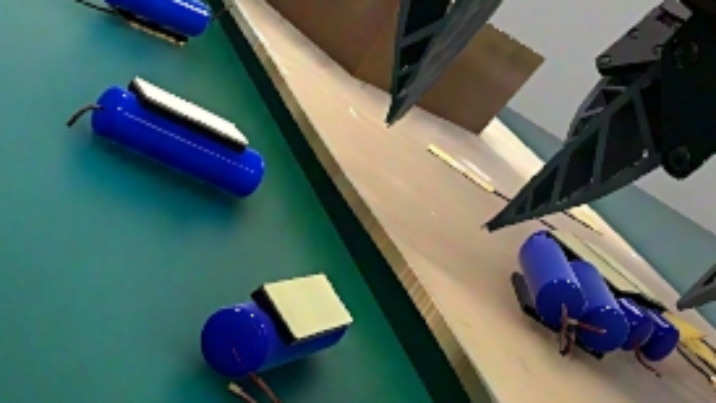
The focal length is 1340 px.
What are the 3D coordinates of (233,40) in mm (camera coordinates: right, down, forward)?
(-72, -92, 771)

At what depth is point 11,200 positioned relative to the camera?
34.6cm

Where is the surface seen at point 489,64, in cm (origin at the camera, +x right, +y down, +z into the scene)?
(8.1, -8.5, 84.5)

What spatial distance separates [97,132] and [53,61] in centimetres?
6.9

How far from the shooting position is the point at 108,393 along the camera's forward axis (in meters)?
0.283

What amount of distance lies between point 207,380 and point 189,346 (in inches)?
0.58

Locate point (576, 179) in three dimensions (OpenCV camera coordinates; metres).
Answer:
(0.050, -0.005, 0.318)

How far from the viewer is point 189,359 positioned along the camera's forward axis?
0.326 meters

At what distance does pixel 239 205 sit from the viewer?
18.69 inches

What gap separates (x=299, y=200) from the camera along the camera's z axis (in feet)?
1.754

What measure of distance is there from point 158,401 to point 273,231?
0.181 m

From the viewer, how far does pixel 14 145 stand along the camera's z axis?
0.386 meters

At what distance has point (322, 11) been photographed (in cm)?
80.1

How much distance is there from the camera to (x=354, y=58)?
2.550 ft

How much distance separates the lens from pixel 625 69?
0.590m

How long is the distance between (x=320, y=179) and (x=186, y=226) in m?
0.161
